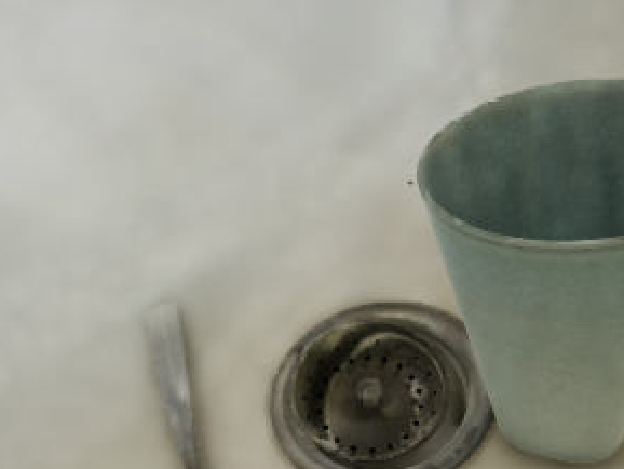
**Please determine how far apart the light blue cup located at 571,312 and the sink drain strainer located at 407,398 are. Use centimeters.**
15.2cm

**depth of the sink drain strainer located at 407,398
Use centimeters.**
27.0cm

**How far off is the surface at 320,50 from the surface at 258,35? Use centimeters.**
4.6cm

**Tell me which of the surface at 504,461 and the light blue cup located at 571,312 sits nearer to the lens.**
the light blue cup located at 571,312

